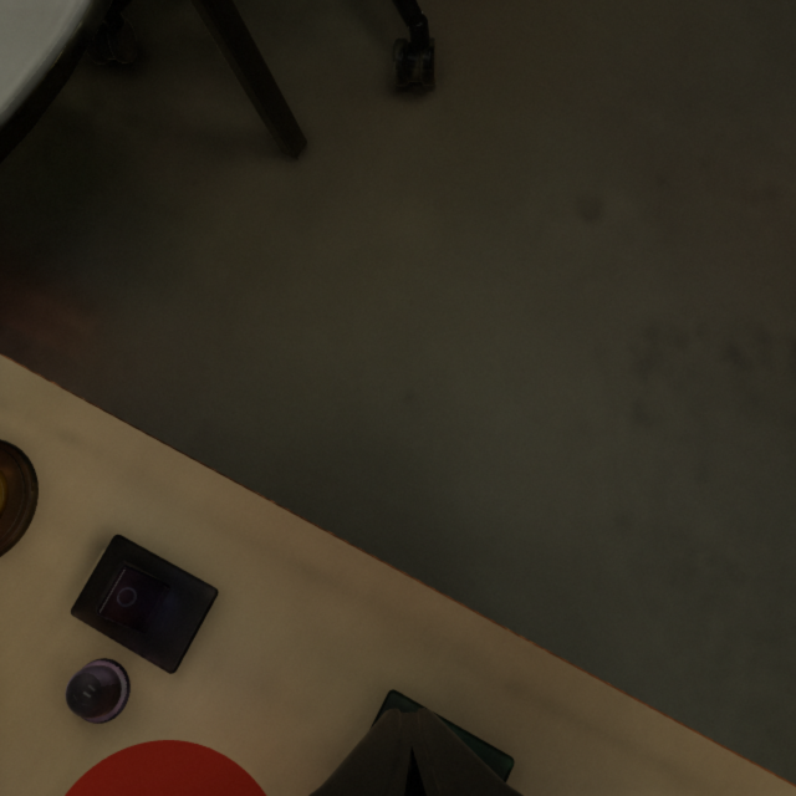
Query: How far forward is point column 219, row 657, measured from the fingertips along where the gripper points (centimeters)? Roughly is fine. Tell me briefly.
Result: 3 cm forward.
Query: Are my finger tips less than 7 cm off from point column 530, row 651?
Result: yes
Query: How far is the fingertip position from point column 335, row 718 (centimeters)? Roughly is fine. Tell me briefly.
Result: Around 3 cm to point column 335, row 718.
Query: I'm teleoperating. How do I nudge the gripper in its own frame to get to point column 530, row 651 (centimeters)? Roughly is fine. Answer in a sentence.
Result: You'd move 2 cm right, 1 cm down and 2 cm forward.
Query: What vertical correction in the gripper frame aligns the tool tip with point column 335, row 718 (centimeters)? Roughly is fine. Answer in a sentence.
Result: The TCP, moving up or down in the gripper's own frame to center on point column 335, row 718, needs to go 2 cm down.
